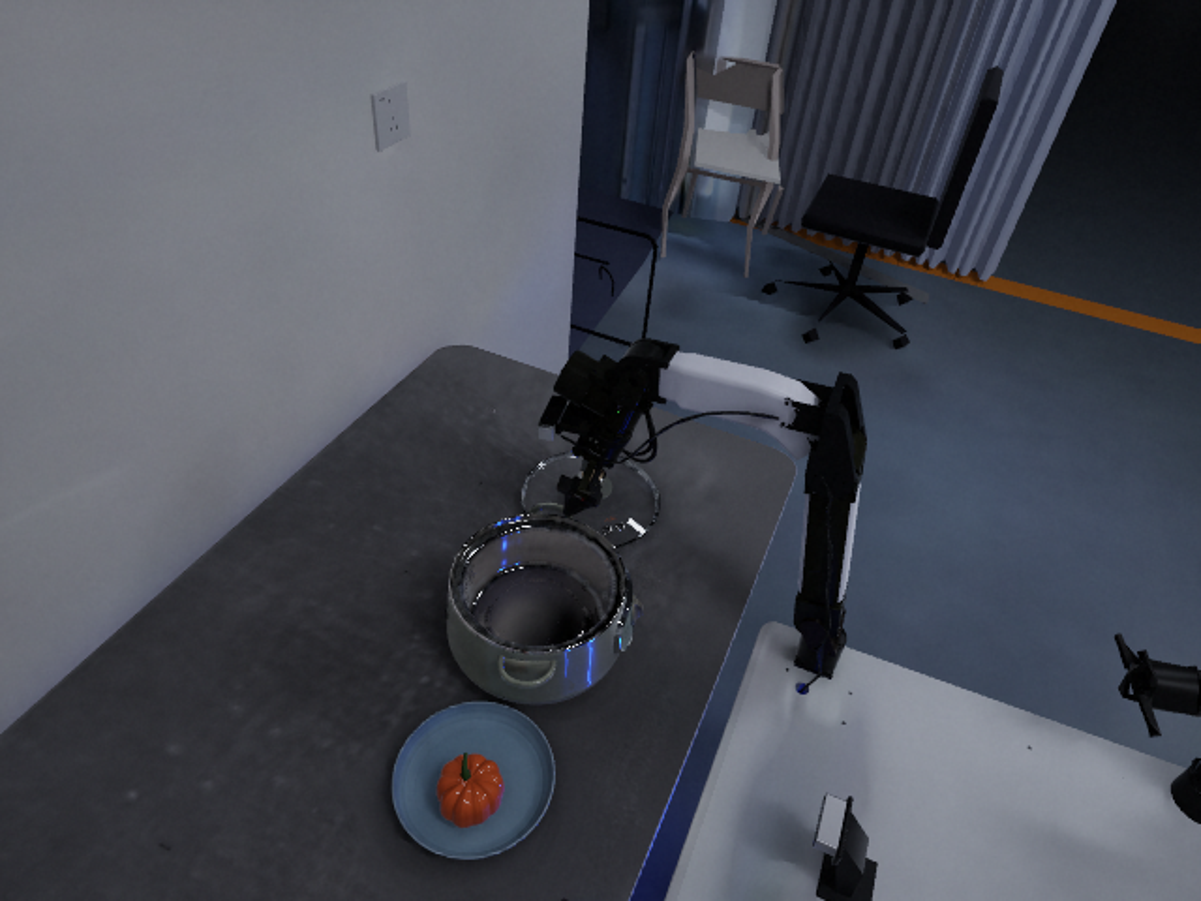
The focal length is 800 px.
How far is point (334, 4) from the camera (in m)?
1.111
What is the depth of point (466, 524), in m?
1.312
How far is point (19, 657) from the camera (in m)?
0.987
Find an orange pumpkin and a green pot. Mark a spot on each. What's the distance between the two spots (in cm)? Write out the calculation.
Orange pumpkin: pixel (481, 781), depth ~ 93.2 cm
Green pot: pixel (575, 597), depth ~ 115.6 cm
Difference in the image plane ~ 20.1 cm
Depth difference = 115.6 - 93.2 = 22.4 cm
Total distance = sqrt(difference in the image plane**2 + depth difference**2) = sqrt(20.1**2 + 22.4**2) = 30.1 cm
